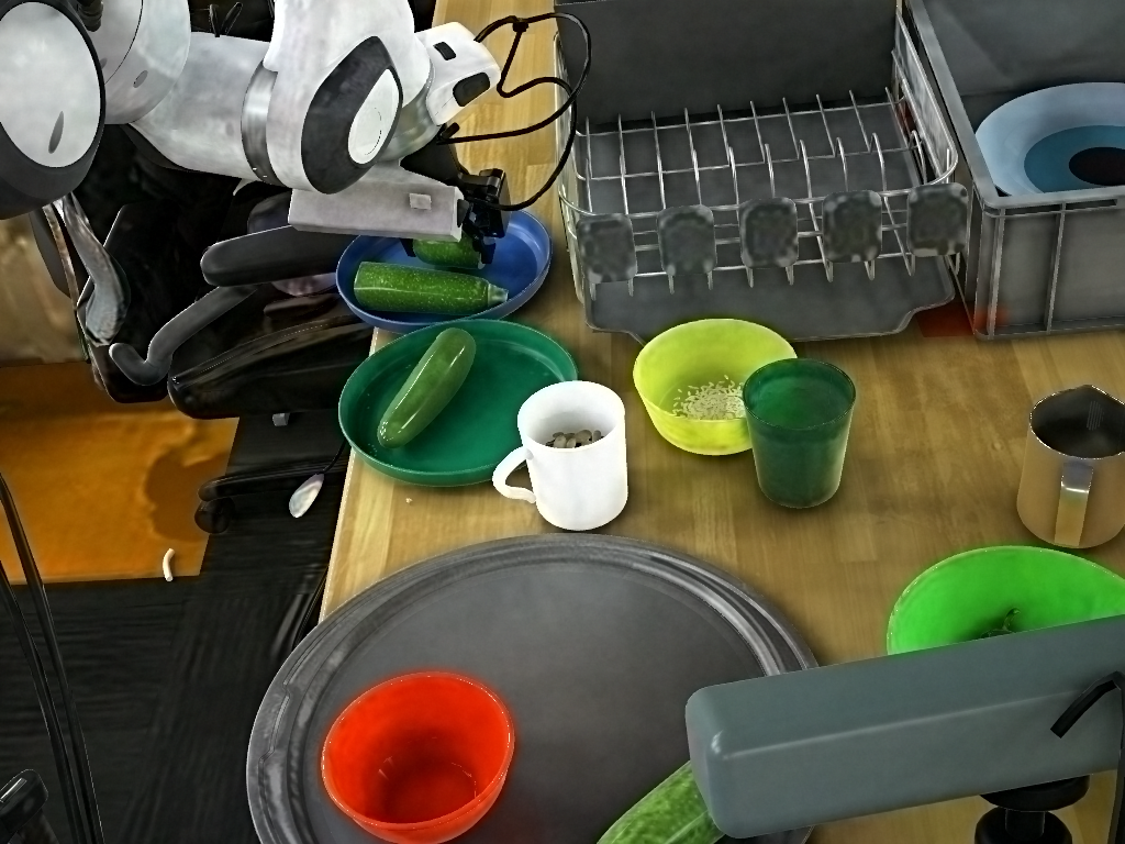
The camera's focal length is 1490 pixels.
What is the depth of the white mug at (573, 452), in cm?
103.8
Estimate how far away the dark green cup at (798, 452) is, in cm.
103.0
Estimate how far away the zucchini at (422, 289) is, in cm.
124.8
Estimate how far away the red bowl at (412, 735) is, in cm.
86.4
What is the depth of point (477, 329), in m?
1.210
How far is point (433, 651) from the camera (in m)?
0.969
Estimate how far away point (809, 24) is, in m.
1.321
